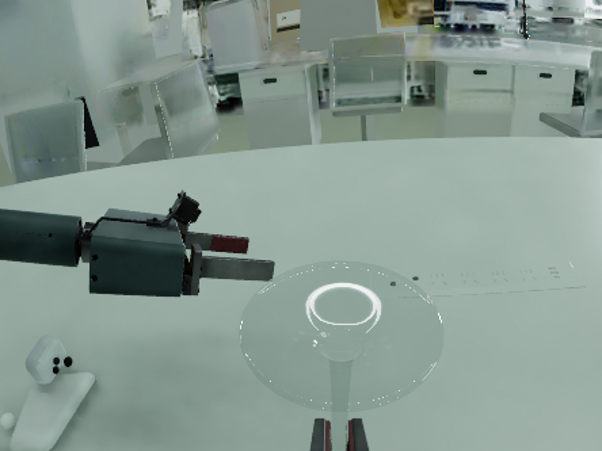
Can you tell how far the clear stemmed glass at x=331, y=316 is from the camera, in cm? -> About 14 centimeters.
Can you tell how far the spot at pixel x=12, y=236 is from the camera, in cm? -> About 30 centimeters.
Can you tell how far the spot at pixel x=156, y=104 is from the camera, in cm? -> About 153 centimeters.
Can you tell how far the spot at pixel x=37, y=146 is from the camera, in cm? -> About 157 centimeters.
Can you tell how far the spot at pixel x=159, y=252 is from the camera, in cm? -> About 30 centimeters.
